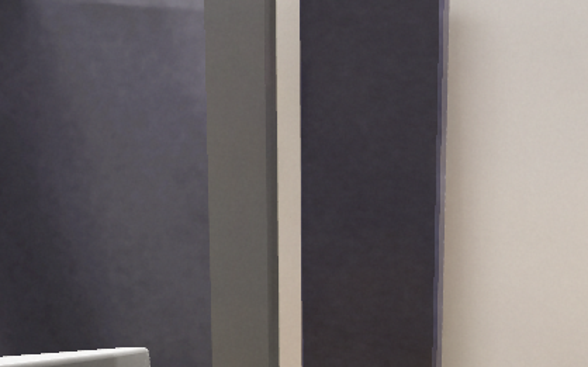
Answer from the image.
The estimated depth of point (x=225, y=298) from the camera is 28.4 centimeters.
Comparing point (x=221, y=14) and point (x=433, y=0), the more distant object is point (x=221, y=14).
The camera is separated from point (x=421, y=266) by 22.4 centimeters.
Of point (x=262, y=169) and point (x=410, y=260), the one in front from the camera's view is point (x=410, y=260).
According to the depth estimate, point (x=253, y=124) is 26.9 centimeters from the camera.
